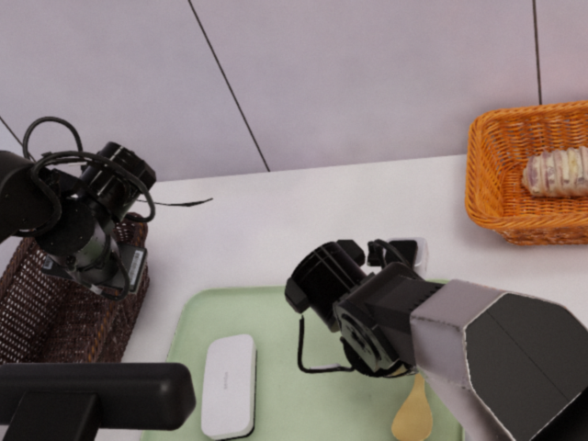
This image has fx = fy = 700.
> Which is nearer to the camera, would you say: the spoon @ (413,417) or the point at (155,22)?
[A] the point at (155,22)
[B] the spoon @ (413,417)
B
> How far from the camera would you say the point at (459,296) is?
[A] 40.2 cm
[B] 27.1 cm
A
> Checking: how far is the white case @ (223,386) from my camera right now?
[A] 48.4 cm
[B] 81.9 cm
B
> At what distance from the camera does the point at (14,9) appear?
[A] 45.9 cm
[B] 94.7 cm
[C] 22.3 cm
B
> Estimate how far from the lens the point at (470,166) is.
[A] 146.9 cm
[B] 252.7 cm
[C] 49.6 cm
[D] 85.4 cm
D
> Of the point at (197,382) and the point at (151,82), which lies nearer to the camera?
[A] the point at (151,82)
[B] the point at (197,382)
B
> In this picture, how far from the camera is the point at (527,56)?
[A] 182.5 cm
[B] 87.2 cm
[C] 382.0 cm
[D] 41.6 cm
B
